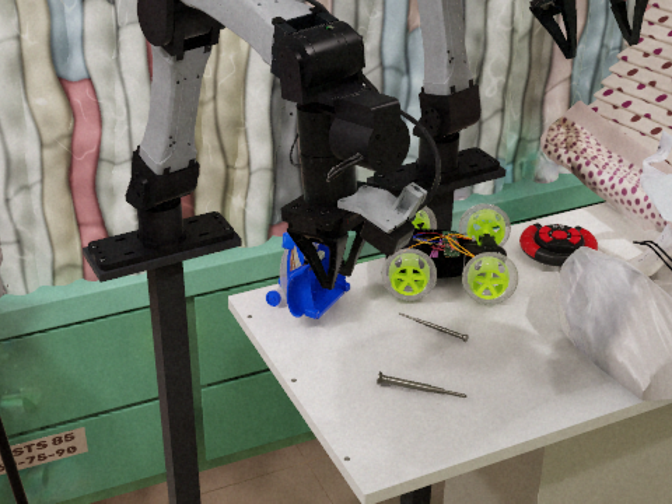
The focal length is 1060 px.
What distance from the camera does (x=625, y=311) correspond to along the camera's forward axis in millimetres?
1247

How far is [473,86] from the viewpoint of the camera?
1.59m

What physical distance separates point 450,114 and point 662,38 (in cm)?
33.0

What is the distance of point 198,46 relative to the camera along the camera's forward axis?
1.26m

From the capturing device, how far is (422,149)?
1646 millimetres

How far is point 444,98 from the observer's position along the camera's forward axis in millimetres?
1566

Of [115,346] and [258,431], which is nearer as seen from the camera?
[115,346]

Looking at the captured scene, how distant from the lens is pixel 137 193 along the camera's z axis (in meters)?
1.41

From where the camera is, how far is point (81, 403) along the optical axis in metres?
2.24

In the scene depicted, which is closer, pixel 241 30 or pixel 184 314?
pixel 241 30

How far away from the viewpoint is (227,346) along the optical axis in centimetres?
232.9

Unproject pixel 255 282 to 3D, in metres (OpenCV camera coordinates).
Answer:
(-0.173, 0.065, 2.283)

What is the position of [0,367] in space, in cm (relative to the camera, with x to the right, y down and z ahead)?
(-67.4, 23.2, 211.6)

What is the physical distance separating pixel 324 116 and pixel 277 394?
1.47m

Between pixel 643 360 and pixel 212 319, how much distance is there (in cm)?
122.4

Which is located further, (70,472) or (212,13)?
(70,472)

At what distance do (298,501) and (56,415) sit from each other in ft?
1.91
